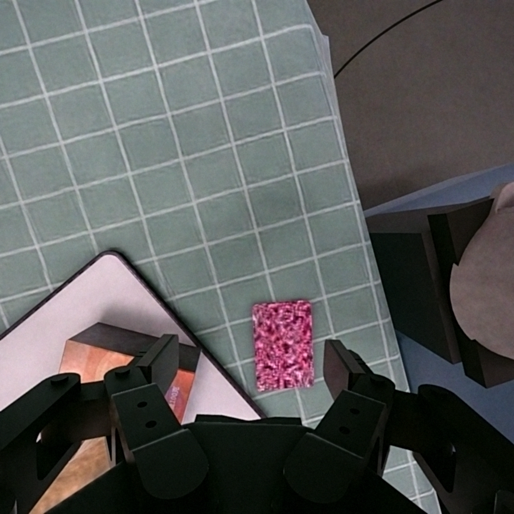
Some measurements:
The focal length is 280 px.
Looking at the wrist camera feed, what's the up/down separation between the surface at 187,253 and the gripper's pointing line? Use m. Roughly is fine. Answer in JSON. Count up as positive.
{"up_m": 0.04}
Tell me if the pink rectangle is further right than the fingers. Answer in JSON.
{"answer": true}
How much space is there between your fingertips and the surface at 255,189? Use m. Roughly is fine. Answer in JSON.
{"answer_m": 0.15}
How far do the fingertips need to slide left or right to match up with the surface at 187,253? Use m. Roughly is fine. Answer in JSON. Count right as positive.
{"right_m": -0.06}
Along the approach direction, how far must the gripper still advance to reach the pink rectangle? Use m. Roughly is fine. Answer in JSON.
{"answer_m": 0.11}
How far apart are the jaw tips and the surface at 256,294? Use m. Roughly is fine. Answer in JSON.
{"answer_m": 0.11}
